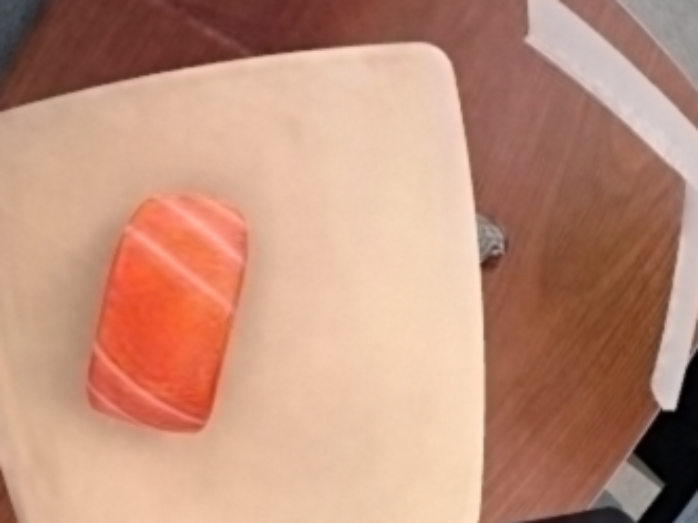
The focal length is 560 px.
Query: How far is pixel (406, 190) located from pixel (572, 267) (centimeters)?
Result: about 16.4 centimeters
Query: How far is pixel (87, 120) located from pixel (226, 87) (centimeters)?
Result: about 3.6 centimeters
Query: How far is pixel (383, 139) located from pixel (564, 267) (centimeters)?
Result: about 16.7 centimeters
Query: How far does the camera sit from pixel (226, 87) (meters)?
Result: about 0.136 meters
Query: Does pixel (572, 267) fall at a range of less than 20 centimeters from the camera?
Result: no
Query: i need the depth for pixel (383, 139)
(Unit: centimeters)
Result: about 14.5 centimeters
